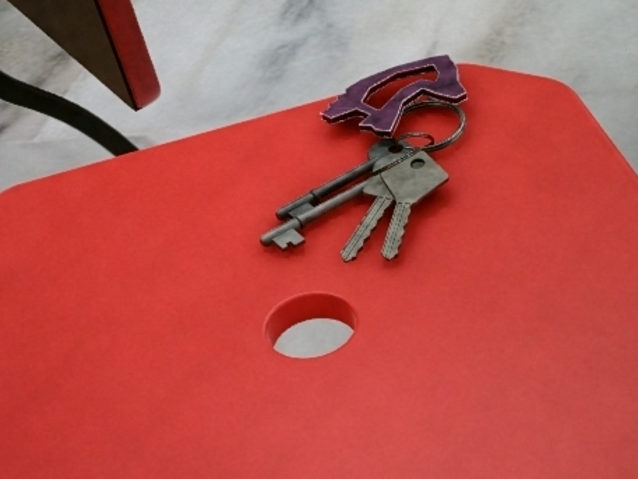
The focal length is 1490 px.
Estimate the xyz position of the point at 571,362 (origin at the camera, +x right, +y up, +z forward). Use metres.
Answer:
(0.084, -0.041, 0.501)

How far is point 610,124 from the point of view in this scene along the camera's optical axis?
1330 millimetres

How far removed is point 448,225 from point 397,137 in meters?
0.062

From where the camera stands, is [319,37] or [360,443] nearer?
[360,443]

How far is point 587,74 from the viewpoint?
54.89 inches

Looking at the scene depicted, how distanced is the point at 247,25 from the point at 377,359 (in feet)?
3.532

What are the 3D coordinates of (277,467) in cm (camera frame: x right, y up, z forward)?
(-1.4, -7.4, 48.5)

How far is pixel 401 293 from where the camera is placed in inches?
21.23

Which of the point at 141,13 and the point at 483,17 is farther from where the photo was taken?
the point at 141,13

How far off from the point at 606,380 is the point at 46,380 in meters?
0.196

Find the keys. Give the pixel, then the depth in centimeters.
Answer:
[406, 172], 57.9 centimeters

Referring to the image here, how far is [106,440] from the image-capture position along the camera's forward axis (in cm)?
50.6

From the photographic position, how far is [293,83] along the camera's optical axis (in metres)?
1.459

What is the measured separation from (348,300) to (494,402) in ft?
0.246

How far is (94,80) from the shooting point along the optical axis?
1520mm

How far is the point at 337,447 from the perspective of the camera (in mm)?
487

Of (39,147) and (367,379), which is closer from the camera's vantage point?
(367,379)

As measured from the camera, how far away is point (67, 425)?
51.4 cm
